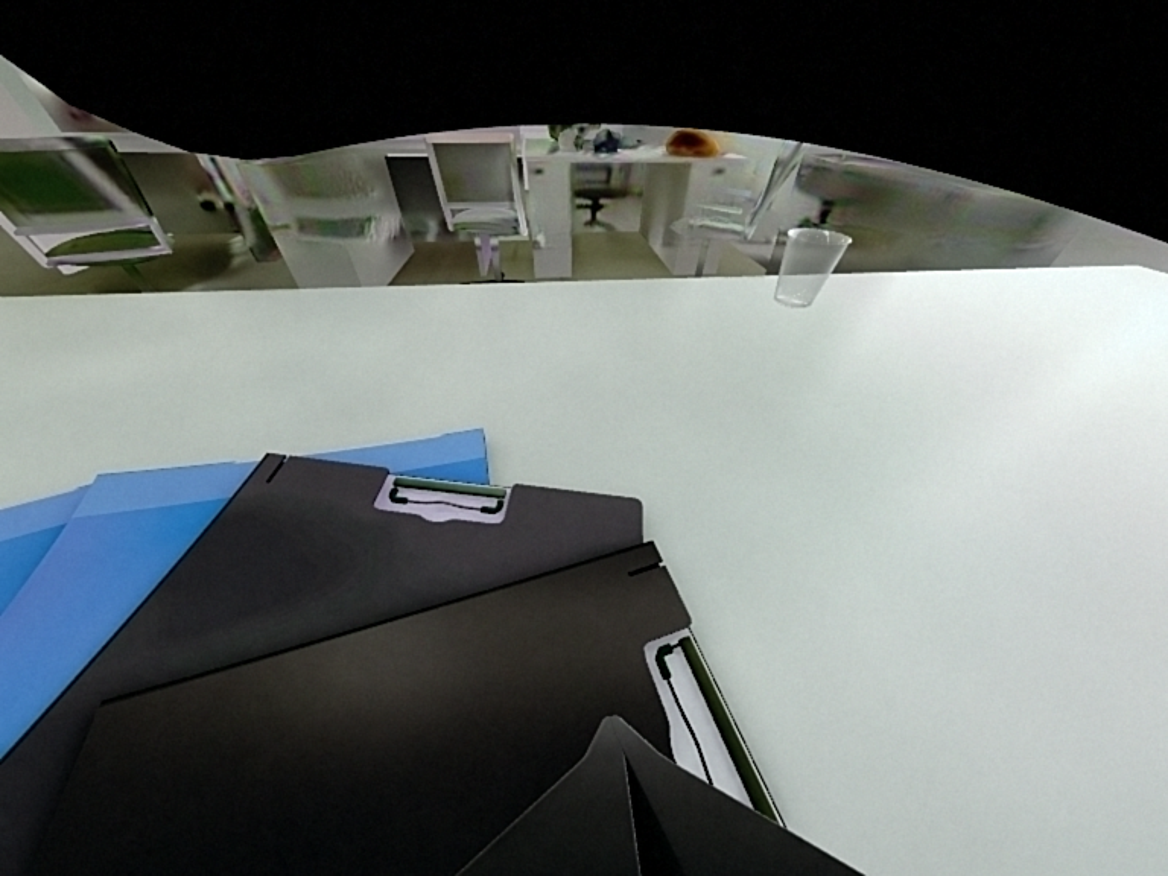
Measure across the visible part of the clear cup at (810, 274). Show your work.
Physical size ≈ 13.2 cm
Edge pixels: (803, 308), (821, 229)
Apparent size = √((821 − 803)² + (308 − 229)²) = 81 px
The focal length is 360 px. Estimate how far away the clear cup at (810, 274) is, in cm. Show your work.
Depth = focal length × physical size ÷ apparent size = 360 × 13.2 ÷ 81 = 58.7 cm
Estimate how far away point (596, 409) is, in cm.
42.2
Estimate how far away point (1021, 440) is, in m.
0.40
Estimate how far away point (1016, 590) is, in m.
0.27
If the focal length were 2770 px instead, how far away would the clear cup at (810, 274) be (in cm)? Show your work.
Depth = focal length × physical size ÷ apparent size = 2770 × 13.2 ÷ 81 = 451.4 cm
